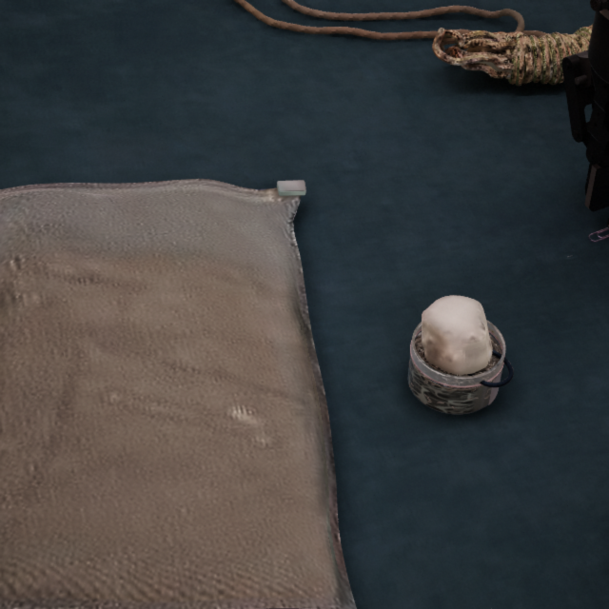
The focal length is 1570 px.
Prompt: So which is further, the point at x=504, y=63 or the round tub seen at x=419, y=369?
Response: the point at x=504, y=63

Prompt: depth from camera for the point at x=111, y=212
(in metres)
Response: 1.030 metres

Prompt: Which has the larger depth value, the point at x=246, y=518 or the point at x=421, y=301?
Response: the point at x=421, y=301

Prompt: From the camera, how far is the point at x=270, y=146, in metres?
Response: 1.148 metres

